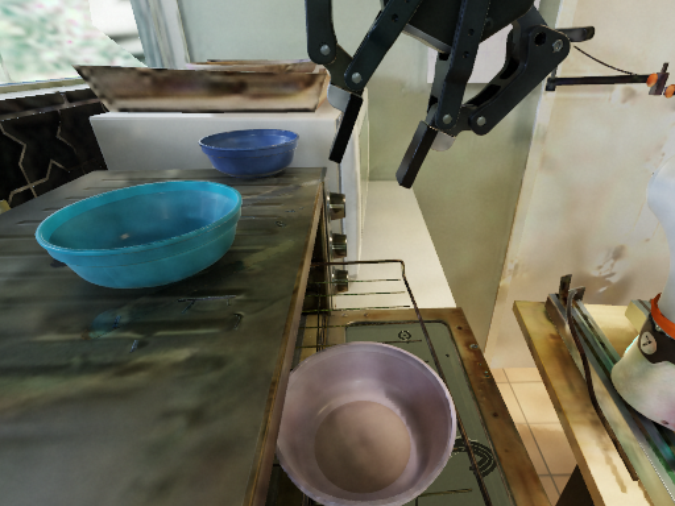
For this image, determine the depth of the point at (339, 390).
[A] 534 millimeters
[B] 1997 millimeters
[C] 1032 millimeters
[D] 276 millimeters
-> D
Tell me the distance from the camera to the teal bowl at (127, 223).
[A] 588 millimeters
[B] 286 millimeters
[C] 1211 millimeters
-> B
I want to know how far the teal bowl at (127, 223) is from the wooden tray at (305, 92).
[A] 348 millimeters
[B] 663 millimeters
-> A
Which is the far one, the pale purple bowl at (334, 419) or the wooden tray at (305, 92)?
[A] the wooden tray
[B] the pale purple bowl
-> A
